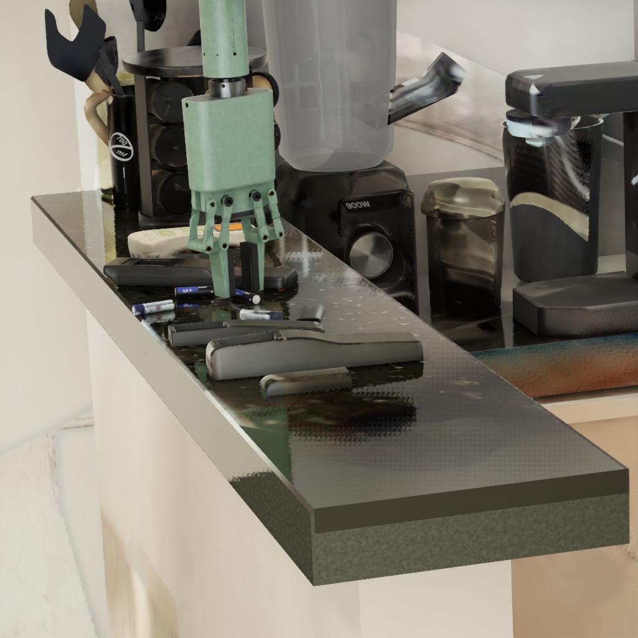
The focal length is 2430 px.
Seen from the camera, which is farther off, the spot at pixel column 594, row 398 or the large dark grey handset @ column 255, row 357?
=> spot at pixel column 594, row 398
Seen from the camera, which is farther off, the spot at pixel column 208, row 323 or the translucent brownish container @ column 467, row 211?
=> translucent brownish container @ column 467, row 211
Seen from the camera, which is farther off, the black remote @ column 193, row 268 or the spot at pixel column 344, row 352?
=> black remote @ column 193, row 268
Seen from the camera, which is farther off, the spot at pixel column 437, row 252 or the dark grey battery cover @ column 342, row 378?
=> spot at pixel column 437, row 252
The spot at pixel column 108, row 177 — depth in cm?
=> 313
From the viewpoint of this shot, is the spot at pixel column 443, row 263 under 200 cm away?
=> No
